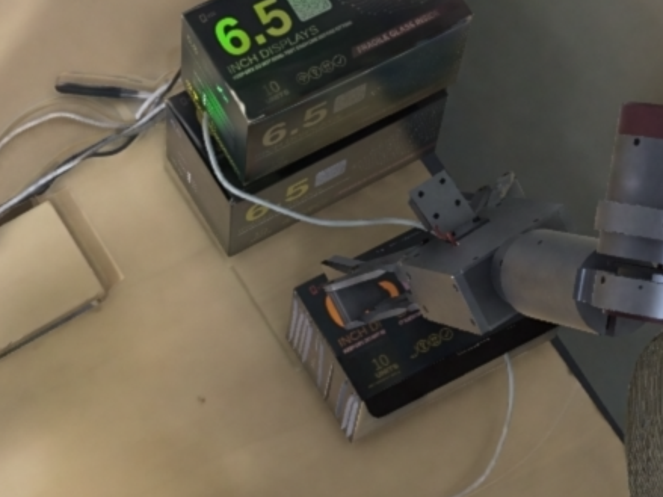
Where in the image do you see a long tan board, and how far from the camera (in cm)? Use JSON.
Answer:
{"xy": [6, 289], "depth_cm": 163.3}

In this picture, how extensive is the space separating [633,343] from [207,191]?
2.568 ft

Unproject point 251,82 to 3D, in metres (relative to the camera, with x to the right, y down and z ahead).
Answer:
(-0.053, -0.111, 1.504)

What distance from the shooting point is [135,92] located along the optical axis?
170.3cm

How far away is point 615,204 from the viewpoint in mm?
1150

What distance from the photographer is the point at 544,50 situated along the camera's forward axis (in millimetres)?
2134

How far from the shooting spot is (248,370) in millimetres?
1630

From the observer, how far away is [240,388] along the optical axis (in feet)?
5.33

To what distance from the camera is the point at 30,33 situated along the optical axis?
172.7 cm

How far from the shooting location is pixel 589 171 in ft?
7.14

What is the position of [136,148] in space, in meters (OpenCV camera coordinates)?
(-0.146, -0.075, 1.694)

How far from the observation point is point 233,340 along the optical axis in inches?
64.51
